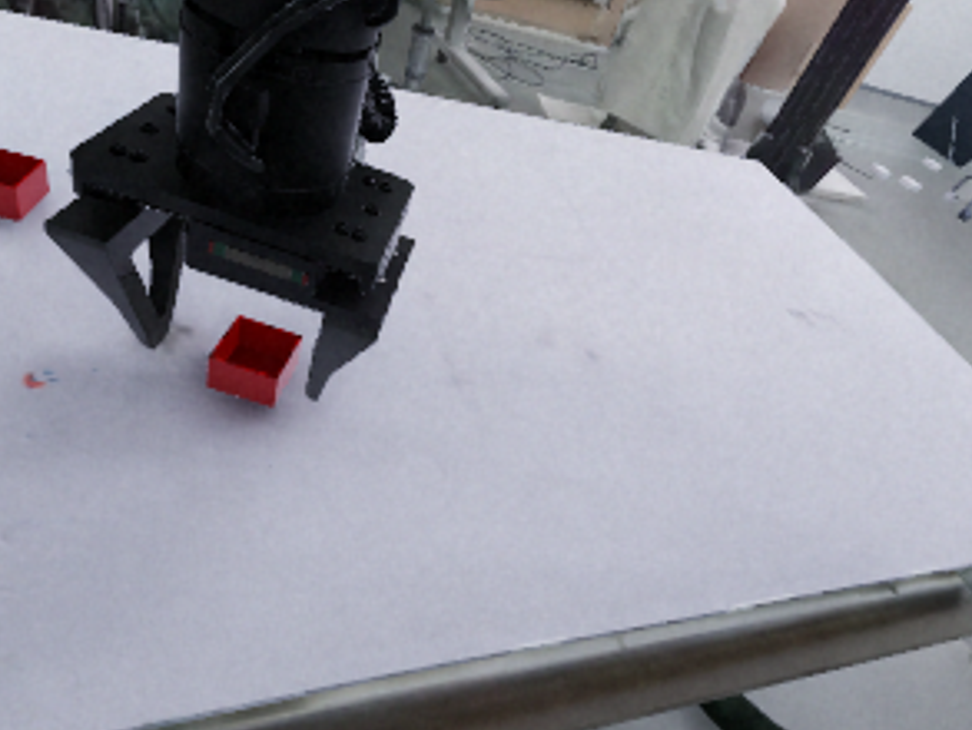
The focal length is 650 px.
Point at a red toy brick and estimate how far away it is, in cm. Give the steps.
Position in the image: (257, 360)
Edges: (215, 348), (291, 373)
Apparent span = √((291 - 215)² + (373 - 348)²) = 80 px
True span ≈ 3.6 cm
Distance = focal length × true span / apparent span = 650 × 3.6 / 80 = 29.2 cm
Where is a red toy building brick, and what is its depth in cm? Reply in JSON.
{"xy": [18, 190], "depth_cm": 32.1}
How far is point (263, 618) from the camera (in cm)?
23.1
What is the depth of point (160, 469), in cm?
26.0
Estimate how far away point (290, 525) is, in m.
0.260
